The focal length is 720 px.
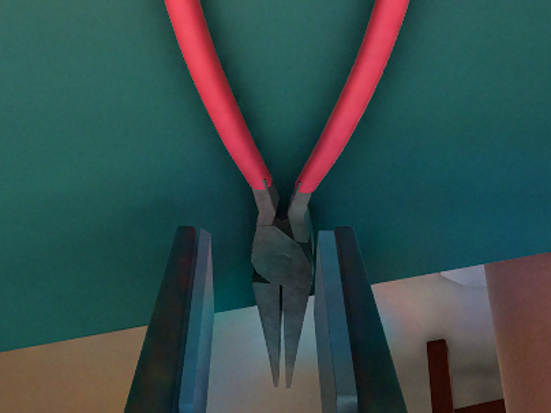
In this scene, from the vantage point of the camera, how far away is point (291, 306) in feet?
0.53

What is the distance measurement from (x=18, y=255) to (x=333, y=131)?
87 mm

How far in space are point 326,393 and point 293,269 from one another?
40mm

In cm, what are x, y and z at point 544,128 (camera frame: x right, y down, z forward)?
(5.1, -1.5, 13.7)

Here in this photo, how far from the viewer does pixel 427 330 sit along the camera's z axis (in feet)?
3.66

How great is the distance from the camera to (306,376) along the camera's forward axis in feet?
3.97

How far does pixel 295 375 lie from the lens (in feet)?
3.98

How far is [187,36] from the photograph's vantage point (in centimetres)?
12.9

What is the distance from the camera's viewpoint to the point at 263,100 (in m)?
0.14

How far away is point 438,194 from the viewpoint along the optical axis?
0.486 ft

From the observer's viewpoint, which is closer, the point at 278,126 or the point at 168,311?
the point at 168,311

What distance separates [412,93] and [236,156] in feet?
0.12

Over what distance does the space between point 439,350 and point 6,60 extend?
1031 millimetres

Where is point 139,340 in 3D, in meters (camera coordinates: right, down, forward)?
(-0.230, 0.227, 1.221)

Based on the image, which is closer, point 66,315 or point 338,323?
point 338,323

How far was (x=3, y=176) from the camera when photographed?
6.37 inches

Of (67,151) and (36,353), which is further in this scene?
(36,353)
